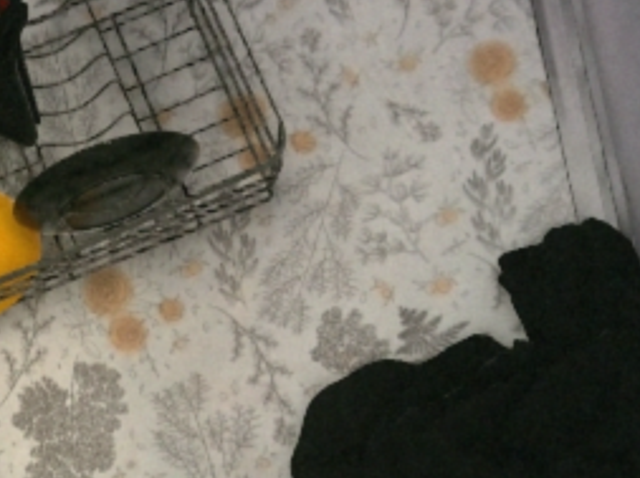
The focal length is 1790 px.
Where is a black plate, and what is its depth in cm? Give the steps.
Location: (130, 170)
Endpoints: (15, 220), (199, 146)
Apparent size = √((199 - 15)² + (220 - 146)²) = 198 px
True size ≈ 14.9 cm
Distance = focal length × true size / apparent size = 1790 × 14.9 / 198 = 134.7 cm
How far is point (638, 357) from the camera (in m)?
1.223
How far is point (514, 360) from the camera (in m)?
1.270
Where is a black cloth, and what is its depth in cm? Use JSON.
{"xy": [595, 426], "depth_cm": 123.7}
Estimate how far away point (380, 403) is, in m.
1.333
